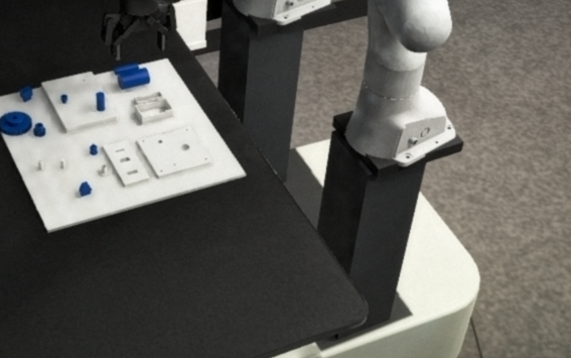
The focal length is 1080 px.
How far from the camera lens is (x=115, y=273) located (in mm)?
1846

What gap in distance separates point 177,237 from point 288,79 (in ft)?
2.43

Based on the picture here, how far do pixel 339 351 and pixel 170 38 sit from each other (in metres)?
0.78

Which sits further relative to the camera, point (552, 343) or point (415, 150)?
point (552, 343)

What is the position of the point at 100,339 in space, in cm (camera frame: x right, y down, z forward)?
(-29.6, 25.5, 174.3)

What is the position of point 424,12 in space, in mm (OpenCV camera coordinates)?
(234, -280, 1805)

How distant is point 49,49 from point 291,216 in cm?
67.8

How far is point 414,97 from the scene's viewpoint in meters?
2.03

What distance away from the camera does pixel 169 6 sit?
2.08 metres

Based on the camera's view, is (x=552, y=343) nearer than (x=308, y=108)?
Yes

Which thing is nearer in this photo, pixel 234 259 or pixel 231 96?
pixel 234 259

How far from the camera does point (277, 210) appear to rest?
6.528 ft

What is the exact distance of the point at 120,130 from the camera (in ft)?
6.90

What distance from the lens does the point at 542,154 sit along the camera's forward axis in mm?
3412

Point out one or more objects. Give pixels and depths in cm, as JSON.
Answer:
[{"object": "white task board", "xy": [136, 170], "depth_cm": 201.5}]

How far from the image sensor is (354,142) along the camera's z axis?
210.0 cm

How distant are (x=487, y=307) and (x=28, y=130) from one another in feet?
4.64

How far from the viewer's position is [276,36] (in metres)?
2.44
